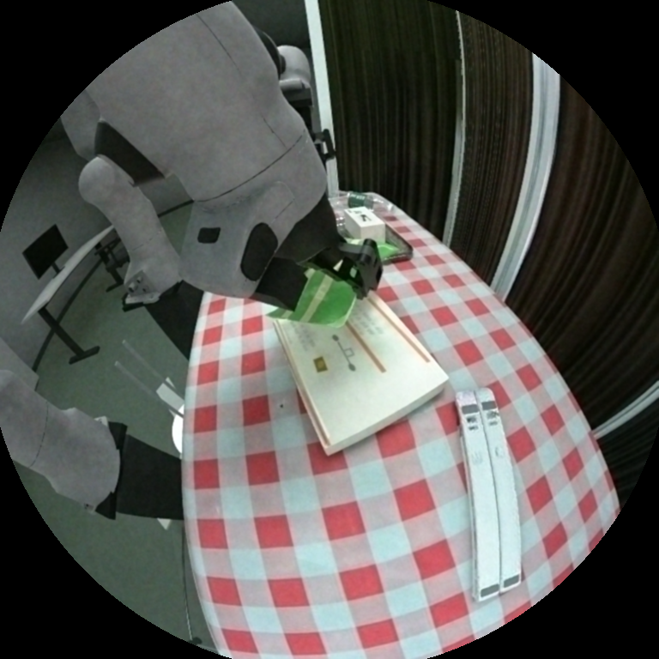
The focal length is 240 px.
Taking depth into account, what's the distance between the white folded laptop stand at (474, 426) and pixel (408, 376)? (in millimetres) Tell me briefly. About 106 mm, straight-line.
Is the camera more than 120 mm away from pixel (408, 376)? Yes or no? Yes.
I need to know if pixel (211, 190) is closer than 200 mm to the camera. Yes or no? Yes.
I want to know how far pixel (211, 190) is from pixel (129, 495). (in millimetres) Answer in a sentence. It comes to 444 mm.
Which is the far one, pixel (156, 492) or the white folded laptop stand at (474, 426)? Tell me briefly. Farther: pixel (156, 492)
